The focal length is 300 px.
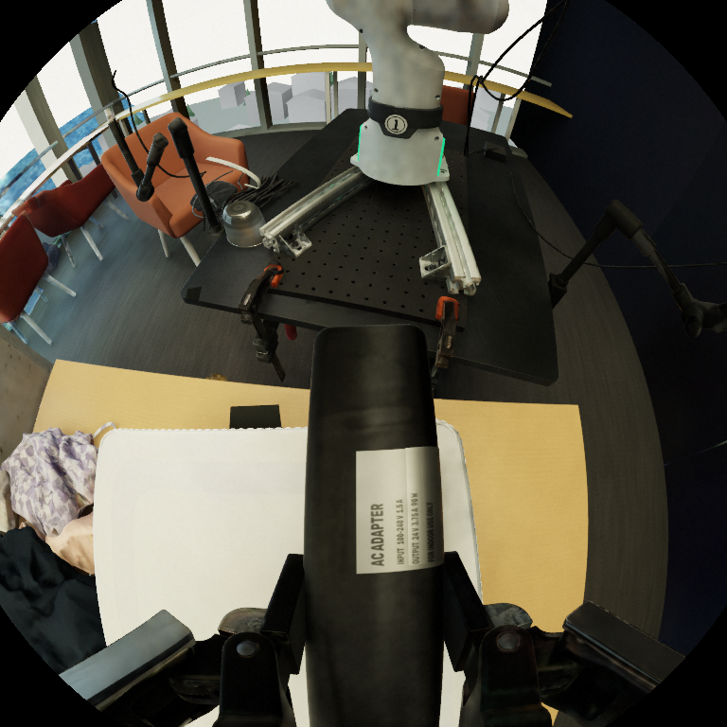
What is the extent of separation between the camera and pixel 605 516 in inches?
35.21

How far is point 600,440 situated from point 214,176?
219.2cm

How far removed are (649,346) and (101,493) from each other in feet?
6.90

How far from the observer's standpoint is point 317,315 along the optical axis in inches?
15.93

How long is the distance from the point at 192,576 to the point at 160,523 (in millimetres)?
41

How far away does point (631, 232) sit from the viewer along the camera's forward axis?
0.27 m

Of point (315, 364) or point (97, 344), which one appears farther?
point (97, 344)

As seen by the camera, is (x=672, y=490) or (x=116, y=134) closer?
(x=116, y=134)

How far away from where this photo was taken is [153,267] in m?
1.45

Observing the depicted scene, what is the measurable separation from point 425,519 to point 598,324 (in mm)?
1853

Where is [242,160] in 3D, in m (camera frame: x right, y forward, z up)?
(-0.568, 1.113, 0.956)

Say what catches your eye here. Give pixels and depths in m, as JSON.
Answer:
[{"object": "metal container", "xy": [239, 228], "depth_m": 0.436}, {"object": "power brick", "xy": [375, 373], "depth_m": 0.103}, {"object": "patterned purple cloth", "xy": [53, 487], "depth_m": 0.207}]

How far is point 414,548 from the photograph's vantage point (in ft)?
0.25

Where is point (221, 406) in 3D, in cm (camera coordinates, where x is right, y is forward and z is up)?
(-17.7, 34.6, -5.4)

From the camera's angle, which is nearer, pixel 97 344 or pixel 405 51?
pixel 405 51

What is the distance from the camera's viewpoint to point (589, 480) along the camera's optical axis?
0.97m

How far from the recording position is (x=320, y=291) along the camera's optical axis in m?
0.41

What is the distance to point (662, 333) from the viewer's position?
1065mm
